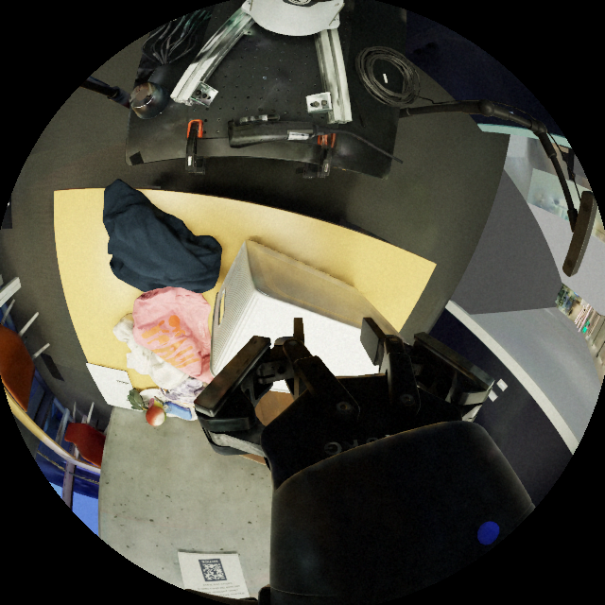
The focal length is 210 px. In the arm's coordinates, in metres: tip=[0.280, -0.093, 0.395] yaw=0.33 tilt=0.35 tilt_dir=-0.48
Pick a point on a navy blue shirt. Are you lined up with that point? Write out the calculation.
Navy blue shirt: pixel (141, 232)
Where the gripper would land: (269, 223)
Error right in the image ≈ -0.274 m
Error up in the image ≈ 0.039 m (measured in the arm's xy plane; from this camera angle, the point appears below the landing spot)
Image right, in the arm's axes = (cos(yaw), sin(yaw)) = (cos(0.33), sin(0.33)) = (0.946, 0.324)
Image up, in the arm's axes = (-sin(yaw), cos(yaw)) = (-0.324, 0.946)
Move = error right * image right + error up * image up = -0.274 * (0.946, 0.324) + 0.039 * (-0.324, 0.946) = (-0.272, -0.052) m
New position = tip + move = (0.280, -0.093) + (-0.272, -0.052) = (0.008, -0.145) m
Distance to move = sqrt((-0.272)^2 + (-0.052)^2) = 0.277 m
Lined up (within 0.02 m)? 0.277 >= 0.02, so no
